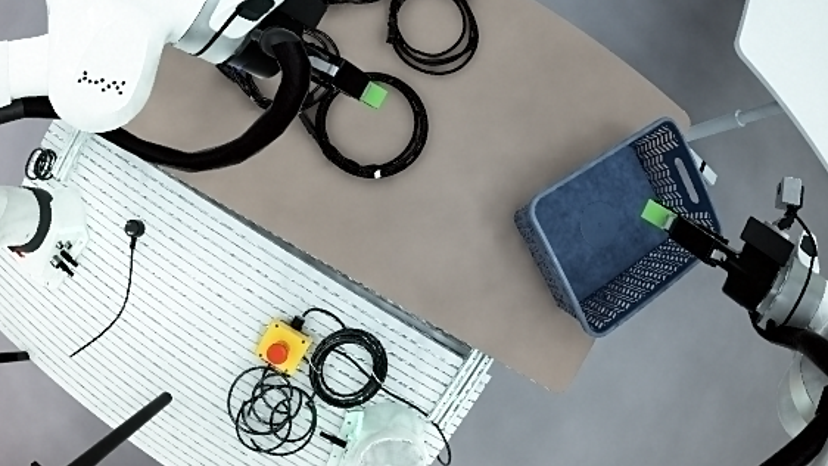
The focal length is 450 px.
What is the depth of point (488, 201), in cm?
68.7
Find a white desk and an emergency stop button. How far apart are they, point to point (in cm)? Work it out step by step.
White desk: at (819, 68), depth ≈ 78.3 cm
Emergency stop button: at (279, 348), depth ≈ 72.9 cm
Difference across the image ≈ 173.9 cm
Depth difference = 78.3 − 72.9 = 5.4 cm
Straight-line distance = √(difference across the image² + depth difference²) = √(173.9² + 5.4²) = 174.0 cm
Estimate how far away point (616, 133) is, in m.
0.68
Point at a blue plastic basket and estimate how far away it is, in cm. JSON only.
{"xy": [572, 247], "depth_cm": 68.7}
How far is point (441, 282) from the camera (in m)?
0.69
